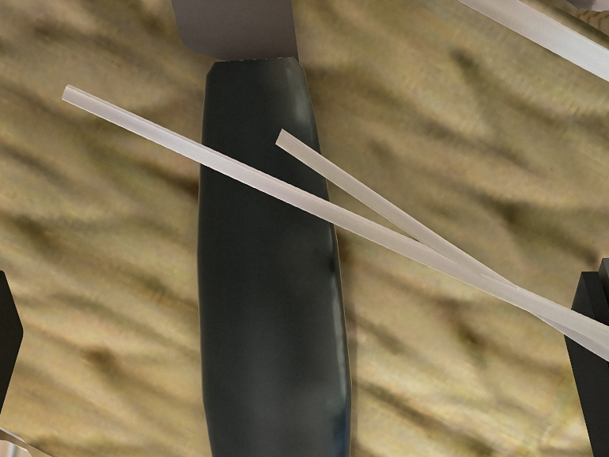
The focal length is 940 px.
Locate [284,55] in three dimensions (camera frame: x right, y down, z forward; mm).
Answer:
(-4, -30, 165)

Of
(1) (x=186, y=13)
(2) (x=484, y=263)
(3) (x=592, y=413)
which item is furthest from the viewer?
(2) (x=484, y=263)

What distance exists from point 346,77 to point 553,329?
6.4 centimetres

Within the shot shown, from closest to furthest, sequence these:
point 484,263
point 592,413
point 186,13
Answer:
point 592,413
point 186,13
point 484,263

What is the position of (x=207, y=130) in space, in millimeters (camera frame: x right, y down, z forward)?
(-17, -17, 163)

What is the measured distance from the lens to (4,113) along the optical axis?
17.4 cm

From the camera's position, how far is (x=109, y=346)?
18.7 centimetres

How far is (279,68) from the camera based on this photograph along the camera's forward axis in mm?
161

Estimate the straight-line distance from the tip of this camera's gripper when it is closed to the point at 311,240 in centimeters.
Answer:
4.7

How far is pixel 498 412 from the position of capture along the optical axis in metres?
0.19

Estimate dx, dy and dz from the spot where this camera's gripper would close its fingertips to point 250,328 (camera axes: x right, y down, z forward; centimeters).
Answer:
(-0.8, 0.9, 4.6)

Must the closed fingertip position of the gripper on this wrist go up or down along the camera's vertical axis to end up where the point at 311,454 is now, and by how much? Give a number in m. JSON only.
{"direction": "down", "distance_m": 0.032}

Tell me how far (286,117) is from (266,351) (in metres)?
0.04

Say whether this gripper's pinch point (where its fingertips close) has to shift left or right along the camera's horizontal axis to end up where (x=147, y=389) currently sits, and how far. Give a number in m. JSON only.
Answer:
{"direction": "left", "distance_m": 0.030}

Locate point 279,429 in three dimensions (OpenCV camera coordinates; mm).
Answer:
(-4, 36, 169)

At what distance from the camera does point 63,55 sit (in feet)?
0.56

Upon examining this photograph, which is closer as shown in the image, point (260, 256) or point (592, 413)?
point (592, 413)

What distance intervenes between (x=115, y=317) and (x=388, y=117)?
0.07 metres

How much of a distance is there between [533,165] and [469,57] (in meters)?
0.02

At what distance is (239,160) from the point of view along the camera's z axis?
0.16m

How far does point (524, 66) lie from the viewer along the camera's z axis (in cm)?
17.3

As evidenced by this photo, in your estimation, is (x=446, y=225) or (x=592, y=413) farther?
(x=446, y=225)

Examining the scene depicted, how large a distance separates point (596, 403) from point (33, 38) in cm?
11.8

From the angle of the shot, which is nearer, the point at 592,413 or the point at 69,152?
the point at 592,413

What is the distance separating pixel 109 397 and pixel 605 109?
0.11 m

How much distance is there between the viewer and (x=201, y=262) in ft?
0.55

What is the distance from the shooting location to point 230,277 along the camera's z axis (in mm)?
164
